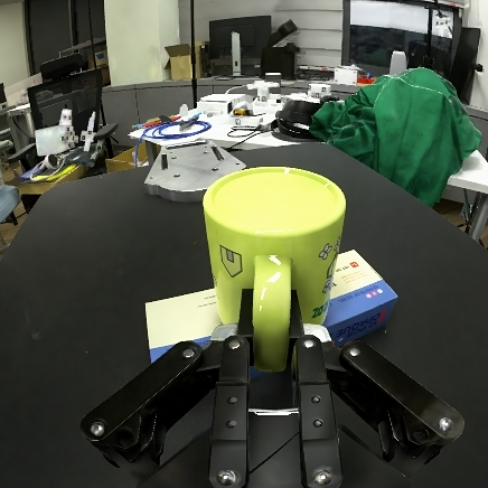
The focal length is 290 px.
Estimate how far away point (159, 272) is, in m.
0.314
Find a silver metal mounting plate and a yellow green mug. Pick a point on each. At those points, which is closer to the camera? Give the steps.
Silver metal mounting plate: at (180, 175), depth ~ 50.0 cm
Yellow green mug: at (300, 233), depth ~ 13.6 cm
Compare the depths: 13.6 < 50.0
Answer: yellow green mug
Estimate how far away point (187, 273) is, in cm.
31.4
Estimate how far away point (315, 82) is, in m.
1.766
